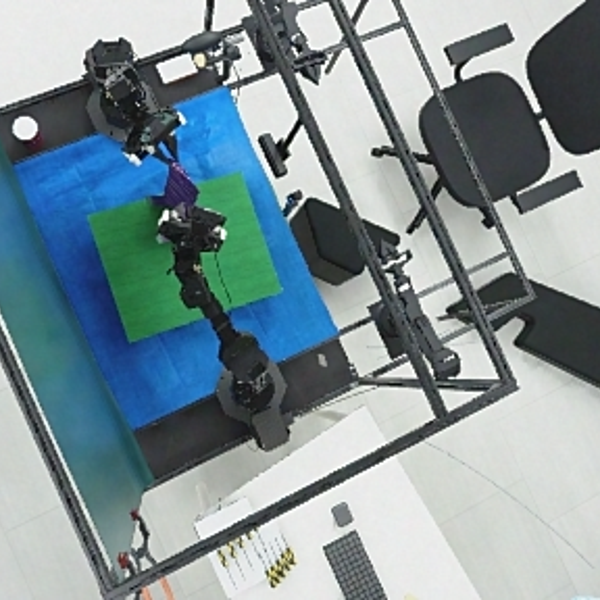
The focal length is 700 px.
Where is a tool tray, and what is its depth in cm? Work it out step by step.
Position in the image: (269, 536)
Edge pixels: (219, 578), (285, 545)
Span in pixels = sqrt((285 - 219)**2 + (578 - 545)**2) = 74 px
Actual span ~ 21.7 cm
Depth = focal length * actual span / span in pixels = 700 * 21.7 / 74 = 205.3 cm
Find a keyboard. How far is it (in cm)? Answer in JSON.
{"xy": [357, 578], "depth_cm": 217.4}
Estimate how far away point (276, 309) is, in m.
2.21
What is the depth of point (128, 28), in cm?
295.9
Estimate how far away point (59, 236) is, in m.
2.11
